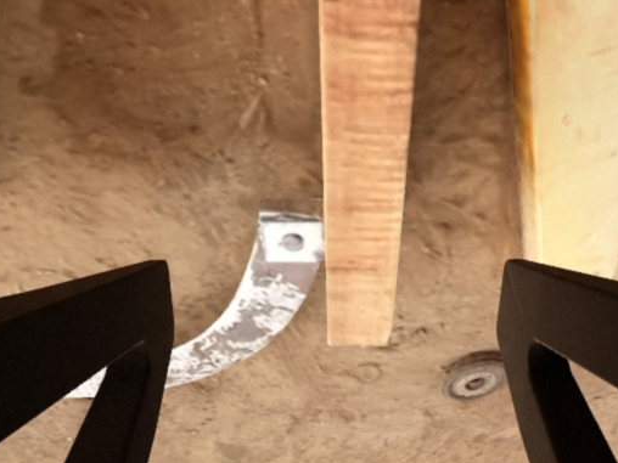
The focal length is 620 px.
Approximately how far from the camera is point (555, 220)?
336 mm

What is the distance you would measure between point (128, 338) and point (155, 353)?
13 mm

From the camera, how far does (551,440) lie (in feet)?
0.266

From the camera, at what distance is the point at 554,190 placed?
31.9 centimetres

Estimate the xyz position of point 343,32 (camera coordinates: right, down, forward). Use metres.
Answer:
(0.010, -0.055, 0.169)

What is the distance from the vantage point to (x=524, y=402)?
89 millimetres

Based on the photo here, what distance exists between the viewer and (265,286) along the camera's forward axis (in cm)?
32.1

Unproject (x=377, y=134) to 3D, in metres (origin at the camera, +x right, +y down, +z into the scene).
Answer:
(0.022, -0.031, 0.194)

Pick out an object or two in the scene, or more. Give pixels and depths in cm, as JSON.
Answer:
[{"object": "reddish board", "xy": [361, 99], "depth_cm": 18.5}]

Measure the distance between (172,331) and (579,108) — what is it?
0.801 feet

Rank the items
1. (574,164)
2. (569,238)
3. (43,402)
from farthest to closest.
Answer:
1. (569,238)
2. (574,164)
3. (43,402)

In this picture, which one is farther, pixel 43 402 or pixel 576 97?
pixel 576 97

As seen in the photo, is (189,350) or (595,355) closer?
(595,355)

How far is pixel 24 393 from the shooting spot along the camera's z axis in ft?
0.180

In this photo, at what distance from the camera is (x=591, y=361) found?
0.069 meters

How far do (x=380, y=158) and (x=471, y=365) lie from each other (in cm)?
32.4

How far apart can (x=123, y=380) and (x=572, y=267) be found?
1.101 ft

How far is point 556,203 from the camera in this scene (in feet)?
1.070
